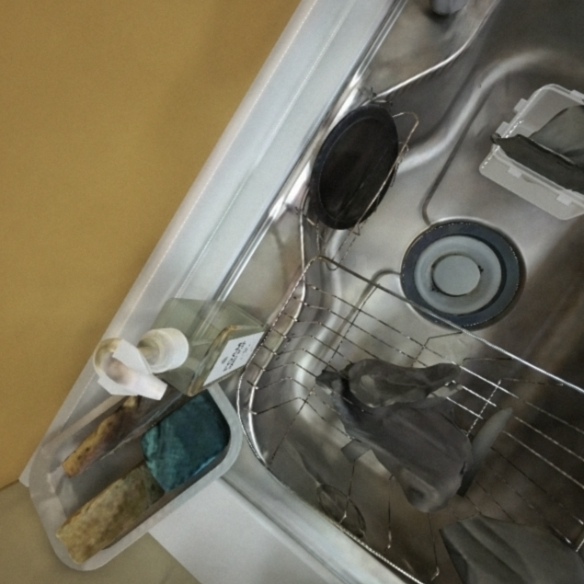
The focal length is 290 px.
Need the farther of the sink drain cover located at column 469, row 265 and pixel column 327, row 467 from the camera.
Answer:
The sink drain cover located at column 469, row 265.
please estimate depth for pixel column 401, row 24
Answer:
Roughly 36.0 cm.
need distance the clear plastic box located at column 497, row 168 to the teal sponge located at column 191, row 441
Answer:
Roughly 58.3 cm.
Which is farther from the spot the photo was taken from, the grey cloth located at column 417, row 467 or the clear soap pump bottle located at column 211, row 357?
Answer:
The grey cloth.
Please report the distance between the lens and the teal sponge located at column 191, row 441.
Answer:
Roughly 30.7 cm.
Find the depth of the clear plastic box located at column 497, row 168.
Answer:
Roughly 45.6 cm.
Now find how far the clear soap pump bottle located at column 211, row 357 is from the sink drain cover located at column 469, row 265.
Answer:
Roughly 48.8 cm.
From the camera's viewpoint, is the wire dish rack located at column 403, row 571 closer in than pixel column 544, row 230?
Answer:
Yes.
